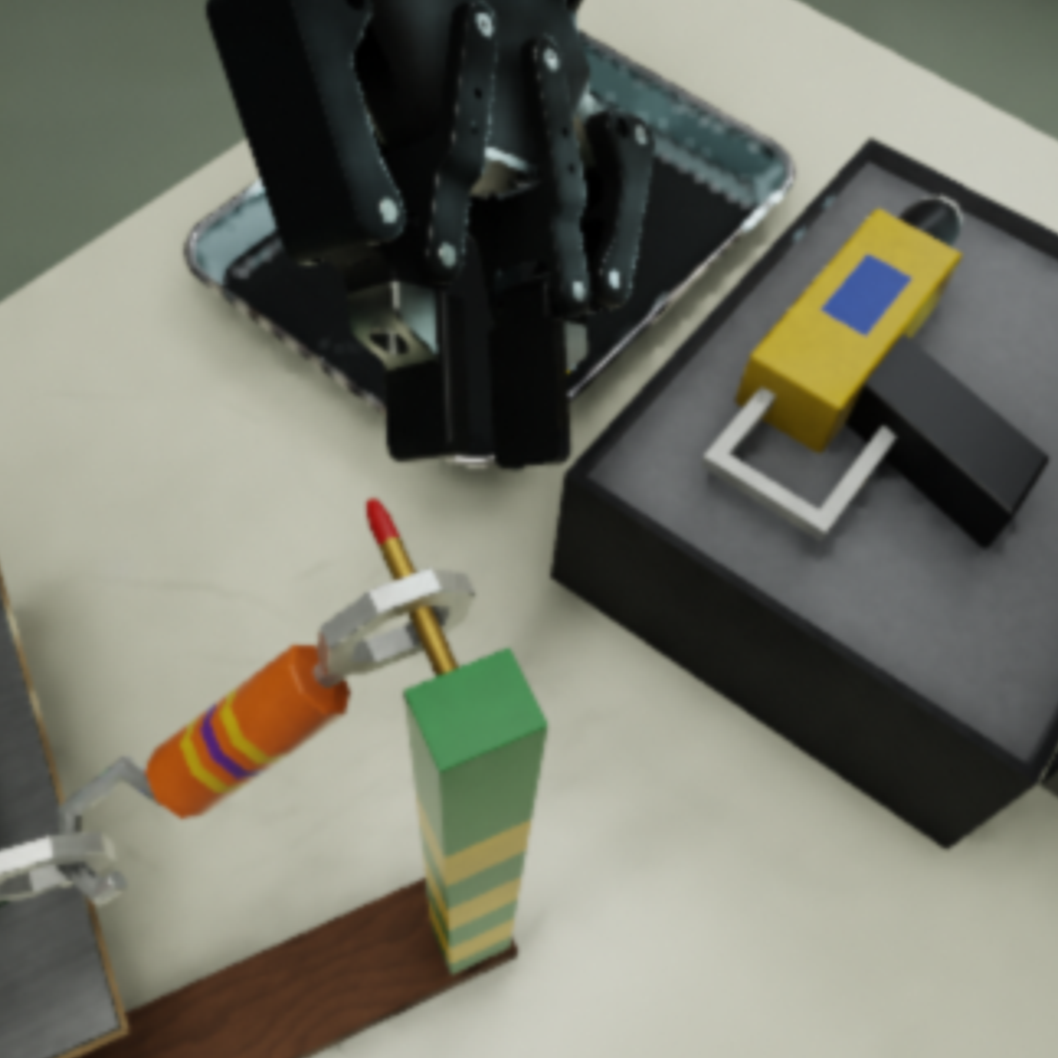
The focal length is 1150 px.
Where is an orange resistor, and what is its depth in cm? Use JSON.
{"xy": [296, 712], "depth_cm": 22.1}
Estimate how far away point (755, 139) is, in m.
0.54
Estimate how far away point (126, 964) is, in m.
0.36
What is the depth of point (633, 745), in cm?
40.8
